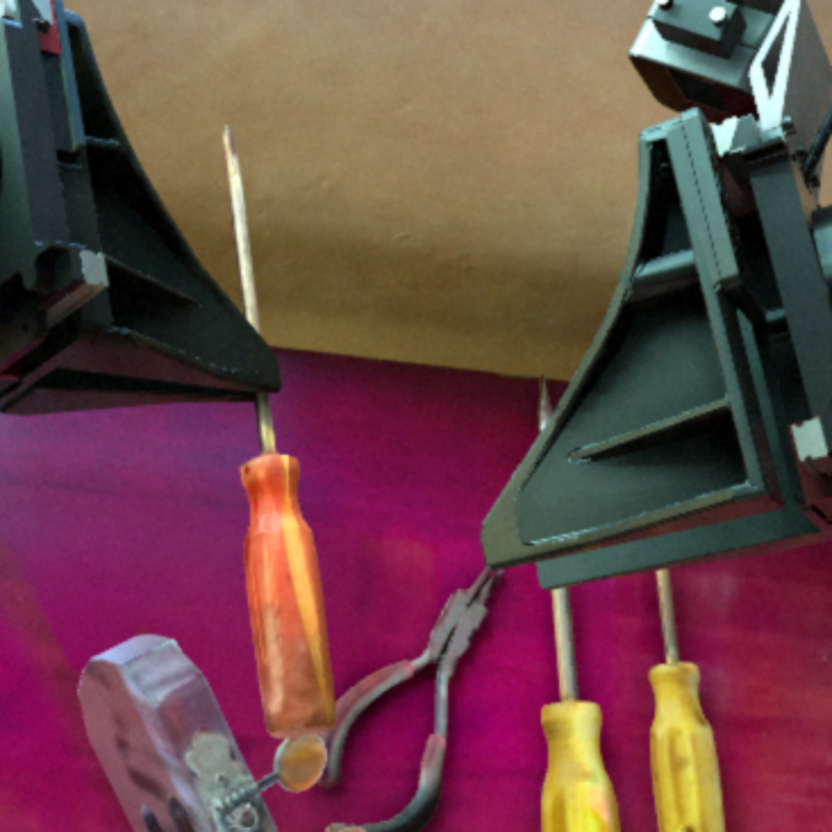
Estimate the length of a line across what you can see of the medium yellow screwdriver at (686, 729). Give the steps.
Actual span ≈ 2.5 cm
Opposite edges: (650, 734), (711, 727)
Span in the image = √((711 - 650)² + (734 - 727)²) = 61 px
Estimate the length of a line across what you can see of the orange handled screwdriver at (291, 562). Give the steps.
Actual span ≈ 2.0 cm
Opposite edges: (245, 568), (318, 559)
Span in the image = √((318 - 245)² + (568 - 559)²) = 74 px
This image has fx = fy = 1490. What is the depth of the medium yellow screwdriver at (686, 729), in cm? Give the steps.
Distance = focal length · actual span / span in the image = 1490 · 2.5 / 61 = 61.1 cm
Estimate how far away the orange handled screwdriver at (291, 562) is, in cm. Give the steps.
Distance = focal length · actual span / span in the image = 1490 · 2.0 / 74 = 40.3 cm
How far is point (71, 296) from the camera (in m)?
0.363
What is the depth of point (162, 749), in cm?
48.8
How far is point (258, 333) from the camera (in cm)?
44.3
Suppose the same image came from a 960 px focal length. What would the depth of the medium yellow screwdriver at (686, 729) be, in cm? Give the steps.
Distance = focal length · actual span / span in the image = 960 · 2.5 / 61 = 39.3 cm
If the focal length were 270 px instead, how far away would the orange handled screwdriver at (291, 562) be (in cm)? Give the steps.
Distance = focal length · actual span / span in the image = 270 · 2.0 / 74 = 7.3 cm
